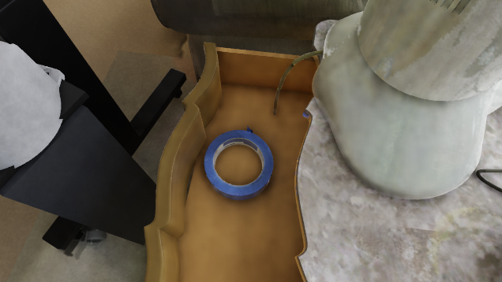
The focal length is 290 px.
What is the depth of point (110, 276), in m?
0.78
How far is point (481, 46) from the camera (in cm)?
20.9
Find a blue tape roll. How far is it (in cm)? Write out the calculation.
Position in the image: (263, 179)
Endpoints: (213, 140), (263, 189)
Size in the image = √((263 − 213)² + (189 − 140)²) = 70 px
True size ≈ 11.0 cm
Depth = focal length × true size / size in the image = 290 × 11.0 / 70 = 45.6 cm
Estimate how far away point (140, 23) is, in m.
1.26
